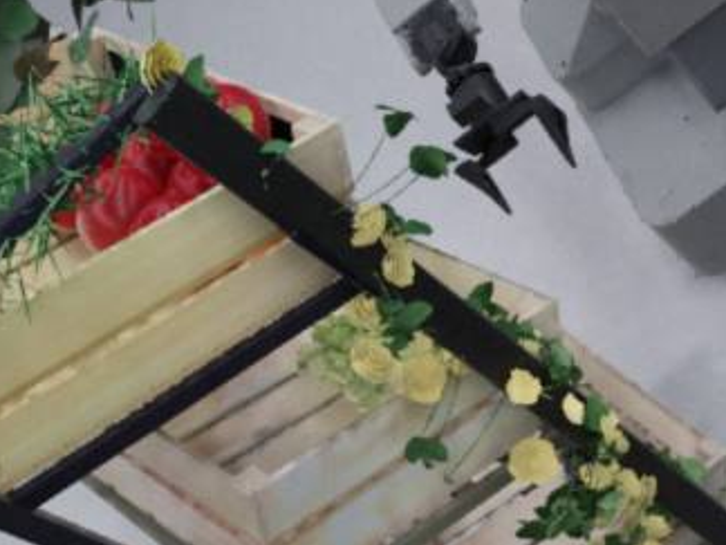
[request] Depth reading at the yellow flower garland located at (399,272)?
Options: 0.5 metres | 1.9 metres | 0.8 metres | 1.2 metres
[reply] 1.2 metres
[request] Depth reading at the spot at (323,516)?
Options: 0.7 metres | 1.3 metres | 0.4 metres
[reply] 1.3 metres
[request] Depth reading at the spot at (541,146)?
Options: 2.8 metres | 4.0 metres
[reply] 2.8 metres
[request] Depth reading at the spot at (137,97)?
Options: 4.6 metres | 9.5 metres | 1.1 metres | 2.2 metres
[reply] 1.1 metres
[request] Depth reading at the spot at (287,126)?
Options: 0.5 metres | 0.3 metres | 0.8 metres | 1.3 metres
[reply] 1.3 metres
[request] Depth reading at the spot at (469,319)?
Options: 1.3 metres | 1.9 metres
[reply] 1.3 metres
